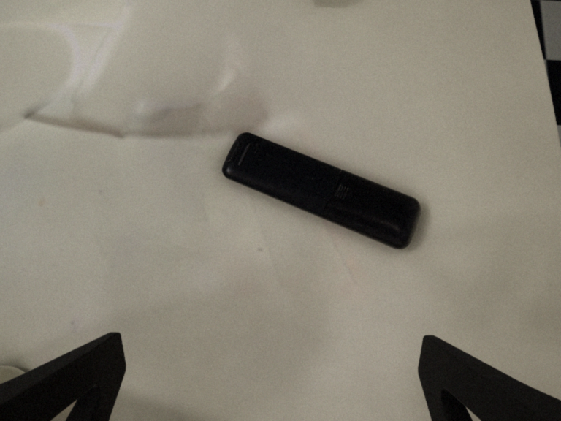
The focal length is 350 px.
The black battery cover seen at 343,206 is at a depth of 236 mm.
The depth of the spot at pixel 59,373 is 76 mm.
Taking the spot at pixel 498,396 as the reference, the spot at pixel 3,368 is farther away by 152 mm.
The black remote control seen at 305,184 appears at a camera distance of 242 mm.
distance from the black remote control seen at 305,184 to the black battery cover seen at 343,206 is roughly 30 mm
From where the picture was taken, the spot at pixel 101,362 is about 93 mm away.
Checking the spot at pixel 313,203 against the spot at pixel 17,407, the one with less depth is the spot at pixel 17,407.
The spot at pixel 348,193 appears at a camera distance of 237 mm.
